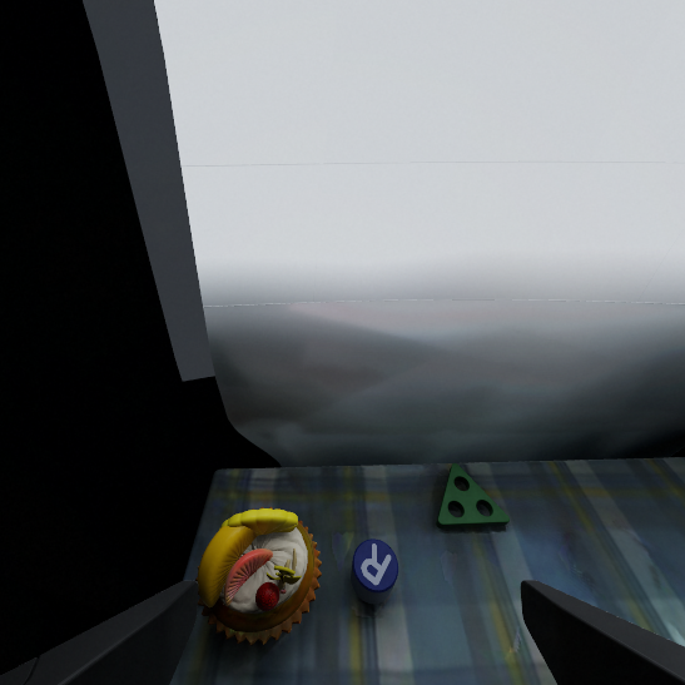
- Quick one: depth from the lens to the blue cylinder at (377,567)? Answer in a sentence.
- The range from the camera to the blue cylinder at (377,567) is 18.7 cm.
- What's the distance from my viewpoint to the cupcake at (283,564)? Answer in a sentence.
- The cupcake at (283,564) has a depth from the camera of 16.7 cm.
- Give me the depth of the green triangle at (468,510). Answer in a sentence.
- The green triangle at (468,510) has a depth from the camera of 23.4 cm.
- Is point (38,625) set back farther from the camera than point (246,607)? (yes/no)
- yes
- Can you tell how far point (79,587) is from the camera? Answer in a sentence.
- Along the camera's viewing axis, point (79,587) is 50.8 cm out.
